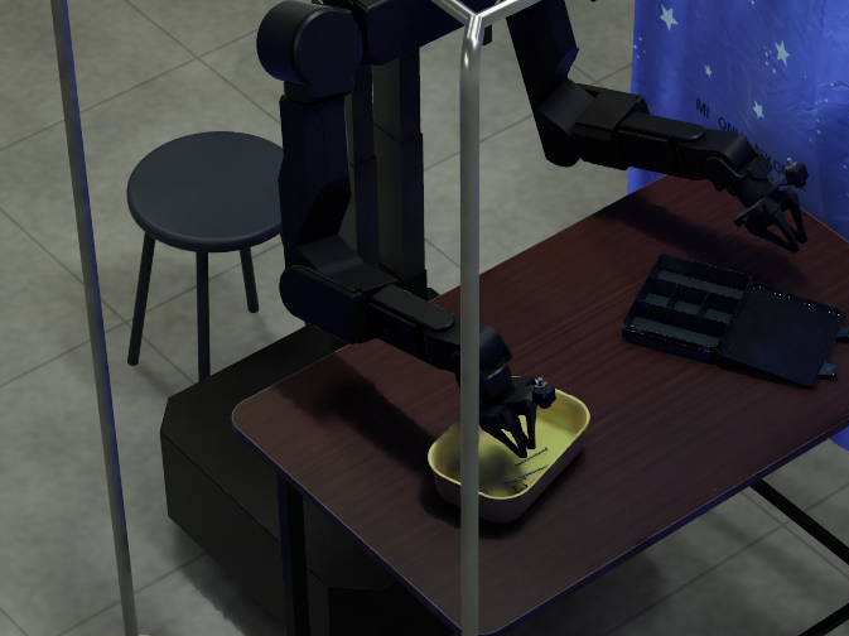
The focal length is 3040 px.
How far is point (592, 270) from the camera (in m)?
4.835
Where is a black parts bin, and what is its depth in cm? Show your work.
Location: (693, 304)
Opposite edges: (637, 295), (832, 347)
Apparent size = sqrt((832 - 637)^2 + (347 - 295)^2) = 202 px
True size ≈ 31.6 cm
Distance = focal length * true size / apparent size = 3040 * 31.6 / 202 = 475.6 cm
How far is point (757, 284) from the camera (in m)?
4.779
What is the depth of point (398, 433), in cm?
456.7
